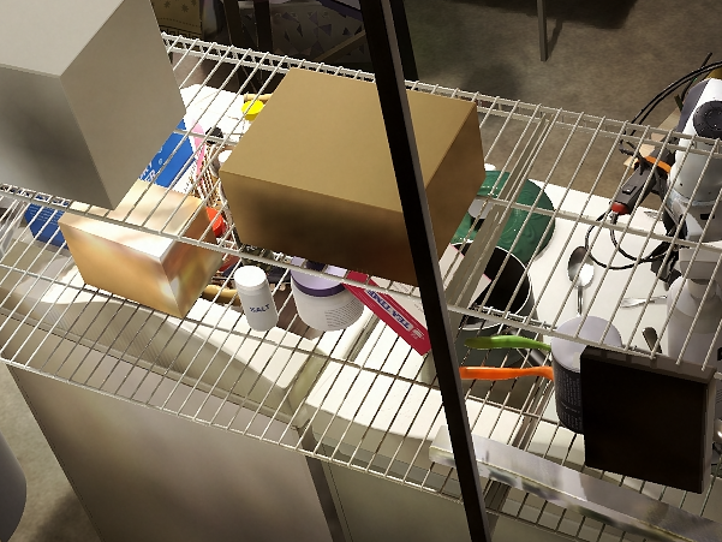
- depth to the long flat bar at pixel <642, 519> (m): 1.72
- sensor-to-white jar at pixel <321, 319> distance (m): 2.00
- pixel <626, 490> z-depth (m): 1.75
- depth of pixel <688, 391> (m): 1.41
